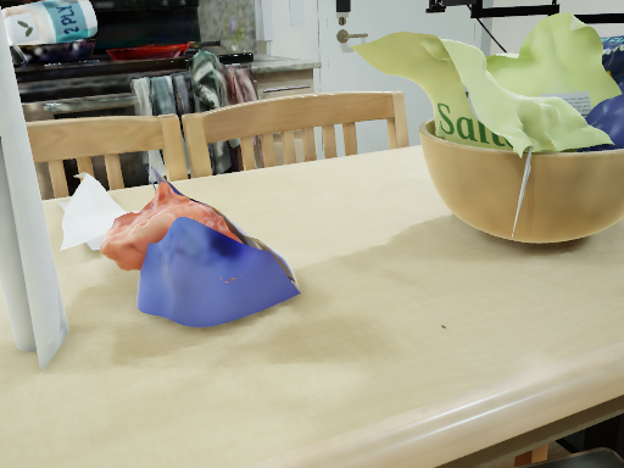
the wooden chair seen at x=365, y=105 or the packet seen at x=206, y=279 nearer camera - the packet
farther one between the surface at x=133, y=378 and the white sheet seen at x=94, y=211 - the white sheet seen at x=94, y=211
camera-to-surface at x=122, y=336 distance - 53.2 cm
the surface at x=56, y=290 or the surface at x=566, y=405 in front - the surface at x=566, y=405
